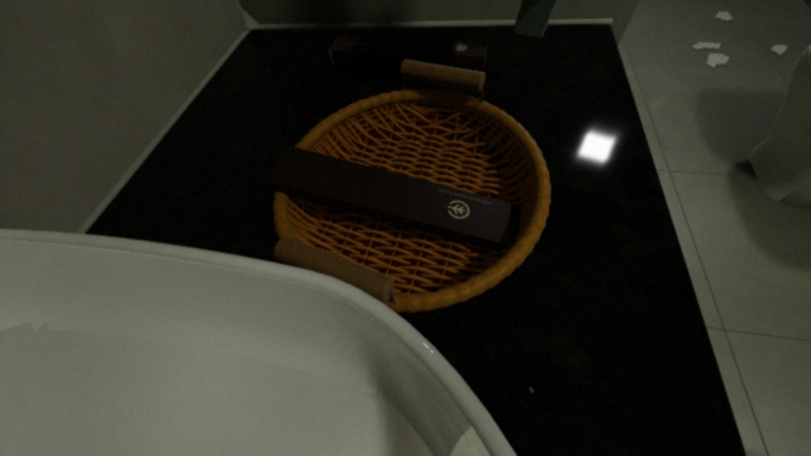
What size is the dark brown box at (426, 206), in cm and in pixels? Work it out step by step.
Physical size ≈ 18.9 cm
Opposite edges: (274, 167), (519, 231)
Apparent size = √((519 − 274)² + (231 − 167)²) = 253 px
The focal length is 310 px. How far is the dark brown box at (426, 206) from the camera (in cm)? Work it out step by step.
Distance from the camera = focal length × physical size / apparent size = 310 × 18.9 / 253 = 23.2 cm
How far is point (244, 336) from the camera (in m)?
0.145
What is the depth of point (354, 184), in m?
0.234
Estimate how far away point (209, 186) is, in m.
0.310
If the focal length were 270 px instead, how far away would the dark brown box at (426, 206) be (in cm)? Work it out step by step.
Distance from the camera = focal length × physical size / apparent size = 270 × 18.9 / 253 = 20.2 cm
